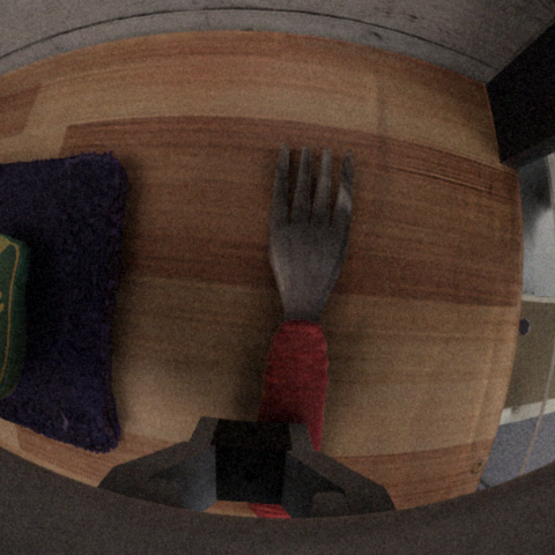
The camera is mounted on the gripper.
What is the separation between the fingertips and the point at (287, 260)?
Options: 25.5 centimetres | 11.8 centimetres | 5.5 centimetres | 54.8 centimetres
5.5 centimetres
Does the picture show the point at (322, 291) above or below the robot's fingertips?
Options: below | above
above
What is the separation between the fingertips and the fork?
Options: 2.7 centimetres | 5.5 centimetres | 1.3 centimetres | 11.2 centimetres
5.5 centimetres
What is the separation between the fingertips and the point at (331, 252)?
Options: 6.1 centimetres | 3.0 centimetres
6.1 centimetres
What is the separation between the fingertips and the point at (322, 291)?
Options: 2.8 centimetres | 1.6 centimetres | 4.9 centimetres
4.9 centimetres
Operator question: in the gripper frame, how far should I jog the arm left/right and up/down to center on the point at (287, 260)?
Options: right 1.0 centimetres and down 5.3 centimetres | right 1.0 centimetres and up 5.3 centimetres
right 1.0 centimetres and up 5.3 centimetres
